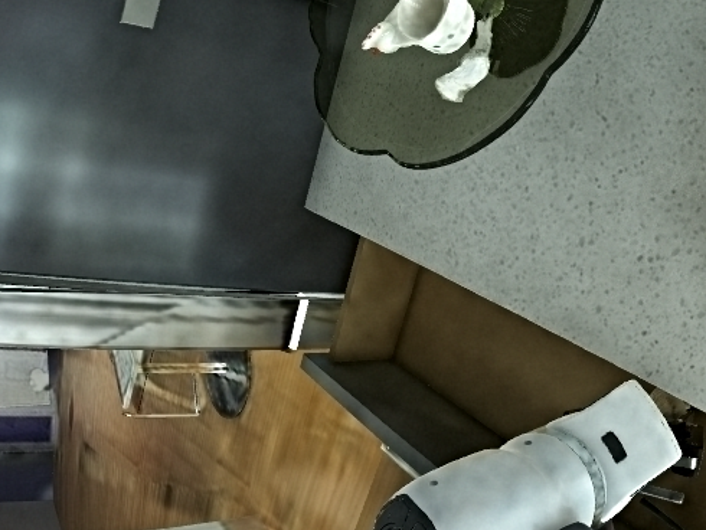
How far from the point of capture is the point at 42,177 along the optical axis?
1.669 feet

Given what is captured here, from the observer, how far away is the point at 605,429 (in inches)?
13.06

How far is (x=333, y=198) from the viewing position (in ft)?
2.163

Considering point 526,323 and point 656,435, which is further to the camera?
point 526,323

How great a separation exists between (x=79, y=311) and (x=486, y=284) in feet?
1.453

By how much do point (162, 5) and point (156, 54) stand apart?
0.172ft

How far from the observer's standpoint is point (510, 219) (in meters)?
0.462

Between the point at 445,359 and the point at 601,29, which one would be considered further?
the point at 445,359

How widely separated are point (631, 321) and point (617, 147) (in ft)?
0.418

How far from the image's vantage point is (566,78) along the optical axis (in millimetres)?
420

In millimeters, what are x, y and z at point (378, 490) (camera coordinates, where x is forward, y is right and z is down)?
(1870, 95, 783)

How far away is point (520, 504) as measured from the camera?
11.11 inches

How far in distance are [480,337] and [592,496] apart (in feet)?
1.303

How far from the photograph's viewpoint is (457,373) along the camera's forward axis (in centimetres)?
73.5

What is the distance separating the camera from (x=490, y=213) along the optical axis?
479mm

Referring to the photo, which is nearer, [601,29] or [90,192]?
[601,29]

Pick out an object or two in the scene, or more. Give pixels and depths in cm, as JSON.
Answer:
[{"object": "garlic skin", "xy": [476, 71], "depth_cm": 34.2}]

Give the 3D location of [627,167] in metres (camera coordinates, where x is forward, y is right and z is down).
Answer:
(0.379, 0.202, -0.070)
